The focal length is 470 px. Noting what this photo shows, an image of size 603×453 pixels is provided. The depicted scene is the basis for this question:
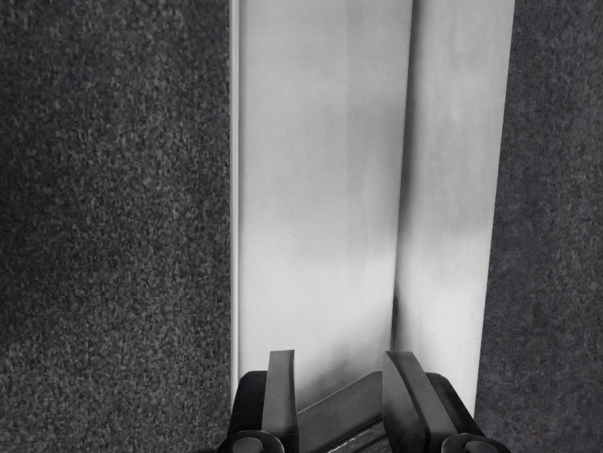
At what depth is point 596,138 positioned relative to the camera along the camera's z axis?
114.3 centimetres

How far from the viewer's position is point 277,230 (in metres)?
0.176

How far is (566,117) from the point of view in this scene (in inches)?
43.84

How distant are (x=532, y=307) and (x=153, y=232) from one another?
919 mm

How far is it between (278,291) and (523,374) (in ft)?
4.029

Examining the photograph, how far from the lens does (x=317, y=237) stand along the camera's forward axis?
180 millimetres

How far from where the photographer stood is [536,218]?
1139 mm

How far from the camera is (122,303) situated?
0.929 metres

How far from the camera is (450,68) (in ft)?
0.536

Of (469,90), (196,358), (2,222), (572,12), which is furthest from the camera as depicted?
(572,12)

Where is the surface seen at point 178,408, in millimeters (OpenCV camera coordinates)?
(-259, 383, 993)

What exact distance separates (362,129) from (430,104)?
2.6 centimetres

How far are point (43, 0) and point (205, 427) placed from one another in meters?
0.876

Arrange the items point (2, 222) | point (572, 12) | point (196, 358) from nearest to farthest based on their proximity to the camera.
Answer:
point (2, 222), point (196, 358), point (572, 12)

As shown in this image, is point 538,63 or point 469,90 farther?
point 538,63

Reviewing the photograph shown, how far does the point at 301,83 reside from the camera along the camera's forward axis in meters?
0.169

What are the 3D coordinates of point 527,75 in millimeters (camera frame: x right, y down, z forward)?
(504, -336, 1070)

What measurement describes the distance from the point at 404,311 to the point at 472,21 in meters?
0.110

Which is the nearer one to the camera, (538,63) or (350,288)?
(350,288)

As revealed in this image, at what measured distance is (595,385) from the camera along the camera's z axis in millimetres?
1275

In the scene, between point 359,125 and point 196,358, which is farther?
point 196,358

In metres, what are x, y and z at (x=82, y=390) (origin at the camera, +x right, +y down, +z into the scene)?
(-0.437, 0.327, 0.937)

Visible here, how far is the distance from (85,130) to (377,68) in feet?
2.673
